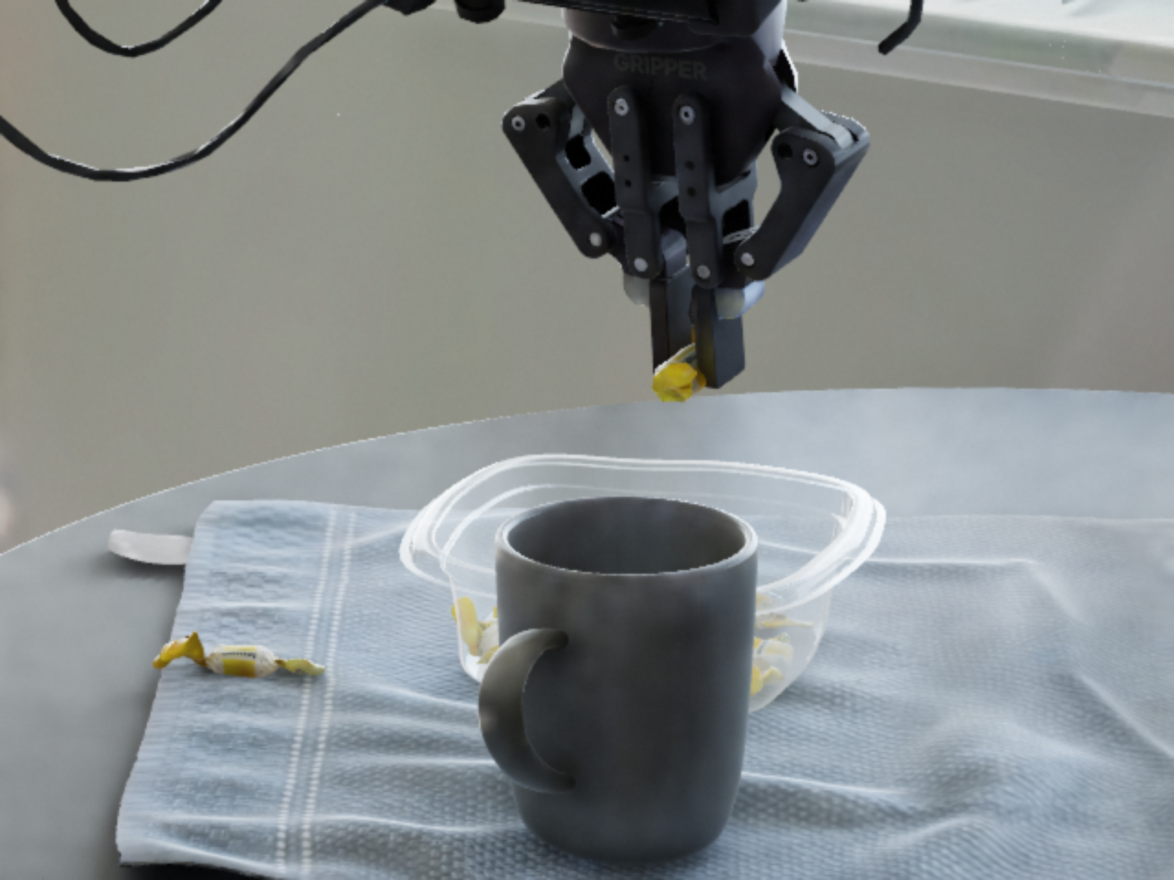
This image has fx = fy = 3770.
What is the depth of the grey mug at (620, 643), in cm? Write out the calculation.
Real size ~ 13.0 cm
Opposite edges: (597, 861), (636, 496)
Apparent size = sqrt((636 - 597)**2 + (861 - 496)**2) = 367 px
Distance = focal length * real size / apparent size = 3770 * 13.0 / 367 = 133.5 cm
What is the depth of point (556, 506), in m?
1.30
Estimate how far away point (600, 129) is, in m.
1.27
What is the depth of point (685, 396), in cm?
127.8
